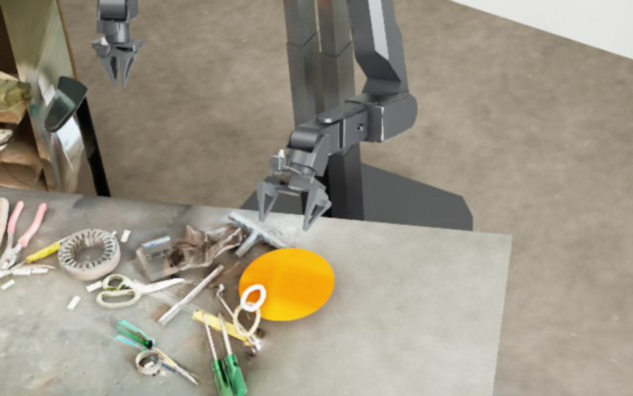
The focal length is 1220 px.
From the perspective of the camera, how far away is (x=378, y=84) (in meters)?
2.686

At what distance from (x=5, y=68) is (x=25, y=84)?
14.64 inches

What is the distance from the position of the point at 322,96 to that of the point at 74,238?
76.7 cm

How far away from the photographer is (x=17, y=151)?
11.983 feet

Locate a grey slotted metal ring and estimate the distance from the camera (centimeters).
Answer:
(69, 250), 263.6 centimeters

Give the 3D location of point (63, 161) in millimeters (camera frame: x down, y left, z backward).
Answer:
(-105, 735, -3559)

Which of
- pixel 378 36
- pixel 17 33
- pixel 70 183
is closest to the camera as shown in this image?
pixel 378 36

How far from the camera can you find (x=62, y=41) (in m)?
3.437

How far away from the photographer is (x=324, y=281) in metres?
2.520

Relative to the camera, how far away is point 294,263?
2562mm

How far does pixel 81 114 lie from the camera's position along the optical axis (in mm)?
3285

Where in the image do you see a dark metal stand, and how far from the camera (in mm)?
(151, 261), 2607 mm

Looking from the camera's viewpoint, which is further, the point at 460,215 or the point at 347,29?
the point at 460,215

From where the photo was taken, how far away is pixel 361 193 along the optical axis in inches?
127.71

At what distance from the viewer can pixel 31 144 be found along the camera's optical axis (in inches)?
144.81

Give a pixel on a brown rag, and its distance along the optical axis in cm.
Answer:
(194, 249), 259.8 cm

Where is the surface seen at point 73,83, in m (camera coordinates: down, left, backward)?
(-0.300, 0.637, -3.208)

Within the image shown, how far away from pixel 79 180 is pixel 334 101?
106.1cm

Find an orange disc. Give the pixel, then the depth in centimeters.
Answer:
(313, 277), 252.9 centimeters

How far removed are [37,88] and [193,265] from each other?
1.005m

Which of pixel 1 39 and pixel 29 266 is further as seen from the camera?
pixel 1 39
